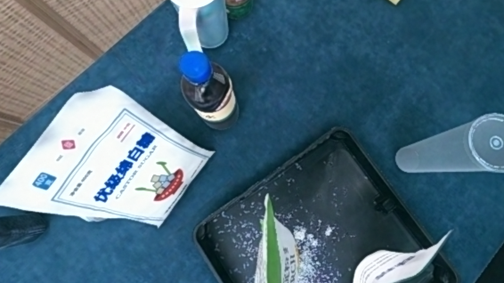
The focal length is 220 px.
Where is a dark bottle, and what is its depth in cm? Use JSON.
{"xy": [222, 109], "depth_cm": 28.2}
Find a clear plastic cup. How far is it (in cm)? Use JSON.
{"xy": [443, 158], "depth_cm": 26.1}
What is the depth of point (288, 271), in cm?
19.5
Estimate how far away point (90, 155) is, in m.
0.23
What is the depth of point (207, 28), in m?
0.33
